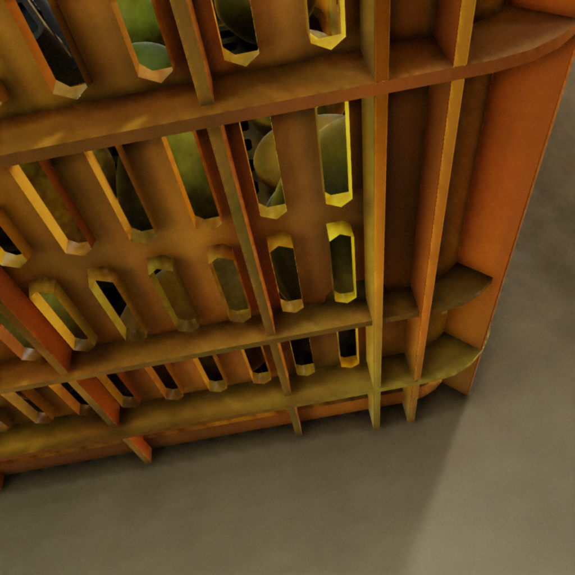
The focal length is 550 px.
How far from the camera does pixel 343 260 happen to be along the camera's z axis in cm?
15.8

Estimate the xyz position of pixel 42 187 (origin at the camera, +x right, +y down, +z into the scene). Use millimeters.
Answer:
(-109, -44, 244)

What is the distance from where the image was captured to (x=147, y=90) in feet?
0.343

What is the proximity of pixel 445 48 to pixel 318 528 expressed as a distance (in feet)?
0.549

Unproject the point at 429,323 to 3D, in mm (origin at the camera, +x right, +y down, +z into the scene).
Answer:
(49, 12, 188)

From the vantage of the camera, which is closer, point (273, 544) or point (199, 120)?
point (199, 120)

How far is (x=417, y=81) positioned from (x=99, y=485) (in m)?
0.196

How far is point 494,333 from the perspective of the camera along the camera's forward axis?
0.786 feet

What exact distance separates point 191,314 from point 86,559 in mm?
100

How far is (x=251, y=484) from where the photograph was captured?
213 millimetres

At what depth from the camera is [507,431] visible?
0.213 metres

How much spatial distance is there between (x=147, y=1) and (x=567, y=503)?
35.7 cm

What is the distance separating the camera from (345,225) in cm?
14.0

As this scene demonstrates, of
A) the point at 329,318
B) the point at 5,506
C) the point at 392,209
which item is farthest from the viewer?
the point at 5,506

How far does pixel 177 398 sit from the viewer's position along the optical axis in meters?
0.194

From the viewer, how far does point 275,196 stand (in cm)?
17.6

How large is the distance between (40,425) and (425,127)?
167 mm

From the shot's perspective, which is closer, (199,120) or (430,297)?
(199,120)

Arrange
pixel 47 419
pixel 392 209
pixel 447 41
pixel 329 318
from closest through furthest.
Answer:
pixel 447 41
pixel 392 209
pixel 329 318
pixel 47 419

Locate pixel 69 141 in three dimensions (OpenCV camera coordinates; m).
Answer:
(-0.039, -0.026, 0.098)

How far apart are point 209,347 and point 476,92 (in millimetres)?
98

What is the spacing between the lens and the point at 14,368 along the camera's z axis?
0.546ft

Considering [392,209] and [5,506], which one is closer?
[392,209]
